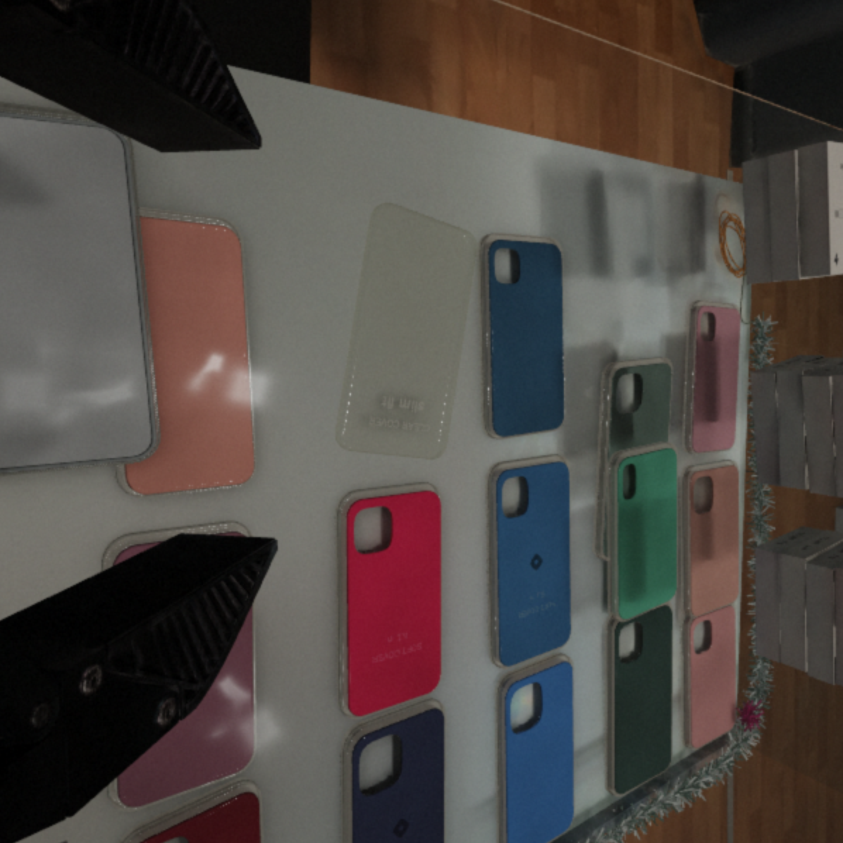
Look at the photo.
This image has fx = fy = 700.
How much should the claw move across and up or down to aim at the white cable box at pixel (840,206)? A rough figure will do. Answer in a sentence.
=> Go 0.25 m to the right and 0.09 m up.
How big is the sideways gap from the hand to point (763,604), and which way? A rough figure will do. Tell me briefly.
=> 0.22 m to the right or so.
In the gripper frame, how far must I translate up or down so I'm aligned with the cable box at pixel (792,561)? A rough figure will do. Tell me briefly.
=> Estimate: 0.15 m down.
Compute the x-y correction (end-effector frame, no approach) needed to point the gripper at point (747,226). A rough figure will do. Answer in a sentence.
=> Correction is 0.20 m to the right and 0.08 m up.
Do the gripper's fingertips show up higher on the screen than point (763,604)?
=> Yes.
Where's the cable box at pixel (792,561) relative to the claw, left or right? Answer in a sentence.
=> It's right for the cable box at pixel (792,561).
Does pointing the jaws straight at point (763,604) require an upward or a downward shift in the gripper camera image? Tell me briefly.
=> Down in the wrist-cam view.
